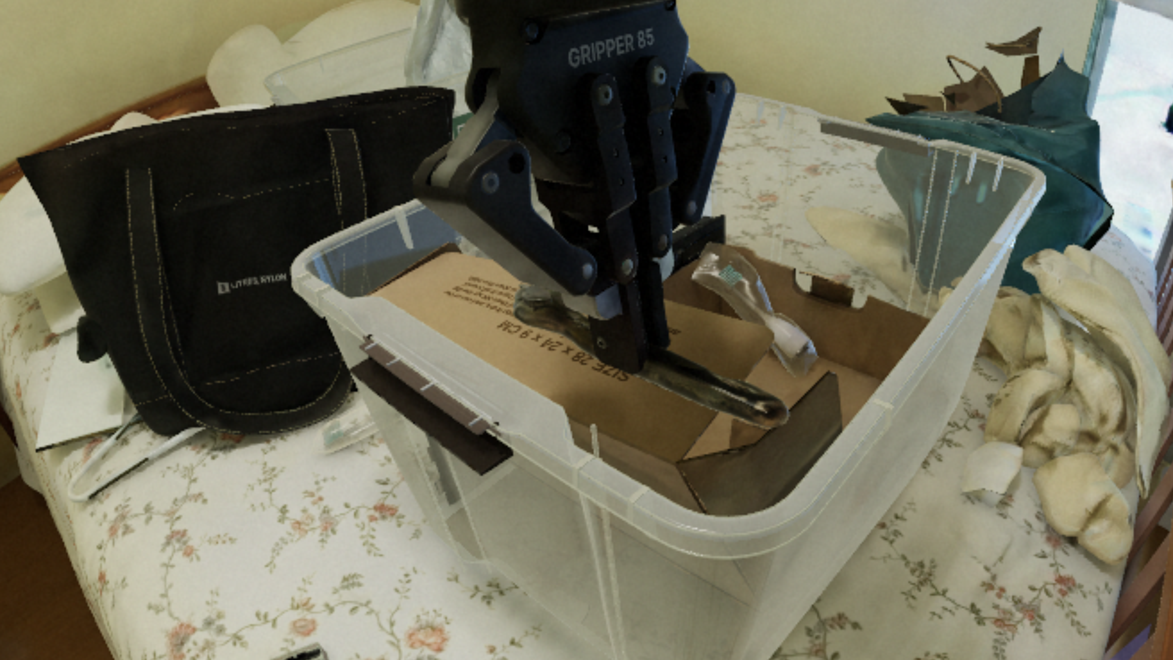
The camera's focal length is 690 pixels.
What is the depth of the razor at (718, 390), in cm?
24.5
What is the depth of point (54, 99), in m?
1.181
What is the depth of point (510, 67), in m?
0.166
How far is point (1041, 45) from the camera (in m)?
1.220
